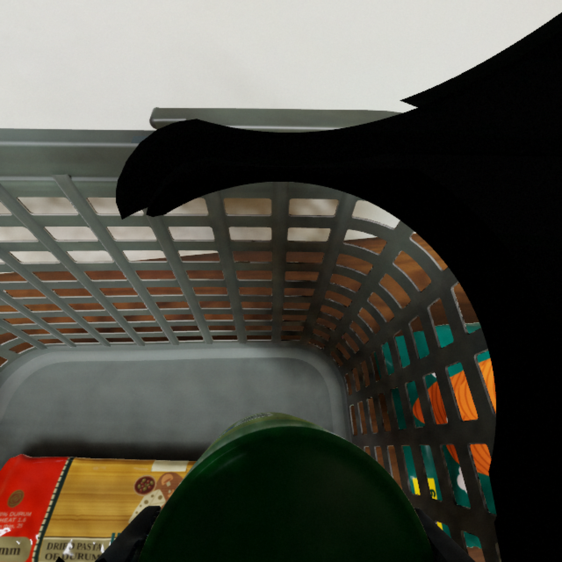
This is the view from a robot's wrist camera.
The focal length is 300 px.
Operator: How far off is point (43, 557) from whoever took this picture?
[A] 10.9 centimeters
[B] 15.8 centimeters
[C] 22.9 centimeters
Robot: [C] 22.9 centimeters
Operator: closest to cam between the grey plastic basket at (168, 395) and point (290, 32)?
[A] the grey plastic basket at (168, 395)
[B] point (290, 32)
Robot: [B] point (290, 32)
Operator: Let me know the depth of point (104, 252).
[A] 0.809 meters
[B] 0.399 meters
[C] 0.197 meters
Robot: [B] 0.399 meters
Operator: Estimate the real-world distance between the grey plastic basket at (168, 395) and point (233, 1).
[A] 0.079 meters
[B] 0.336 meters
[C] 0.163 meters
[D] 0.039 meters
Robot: [B] 0.336 meters
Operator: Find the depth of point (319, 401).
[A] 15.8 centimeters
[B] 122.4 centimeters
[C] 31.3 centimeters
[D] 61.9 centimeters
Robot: [C] 31.3 centimeters
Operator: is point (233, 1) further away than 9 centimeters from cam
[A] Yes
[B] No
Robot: [A] Yes
